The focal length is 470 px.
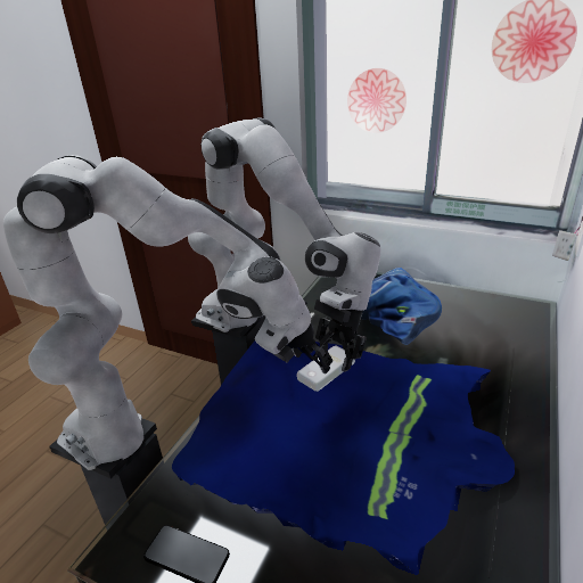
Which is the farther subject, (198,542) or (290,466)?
(290,466)

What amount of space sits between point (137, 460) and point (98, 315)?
40.9cm

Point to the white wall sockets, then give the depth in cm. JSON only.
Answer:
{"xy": [563, 244], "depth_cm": 151.7}

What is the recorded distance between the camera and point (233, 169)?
1320mm

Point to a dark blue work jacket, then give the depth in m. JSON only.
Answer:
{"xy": [358, 453], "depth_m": 1.133}

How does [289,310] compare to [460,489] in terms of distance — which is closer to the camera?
[289,310]

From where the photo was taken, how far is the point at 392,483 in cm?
105.8

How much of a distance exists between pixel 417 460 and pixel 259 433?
0.395m

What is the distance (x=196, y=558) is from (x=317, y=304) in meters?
0.599

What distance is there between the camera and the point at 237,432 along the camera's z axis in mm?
1213

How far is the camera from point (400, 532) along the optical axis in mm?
938

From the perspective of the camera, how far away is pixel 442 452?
3.677ft

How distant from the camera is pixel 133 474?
3.876 feet

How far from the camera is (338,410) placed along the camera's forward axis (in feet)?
4.137

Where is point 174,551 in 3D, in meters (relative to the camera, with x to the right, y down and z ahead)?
(-0.236, 0.526, 0.945)

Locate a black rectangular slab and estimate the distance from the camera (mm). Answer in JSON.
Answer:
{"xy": [210, 559], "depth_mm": 927}

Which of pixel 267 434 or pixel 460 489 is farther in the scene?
pixel 267 434

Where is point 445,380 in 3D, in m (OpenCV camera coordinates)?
(0.434, 0.251, 1.315)

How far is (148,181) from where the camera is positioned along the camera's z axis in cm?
86.4

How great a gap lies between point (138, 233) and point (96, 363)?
1.049ft
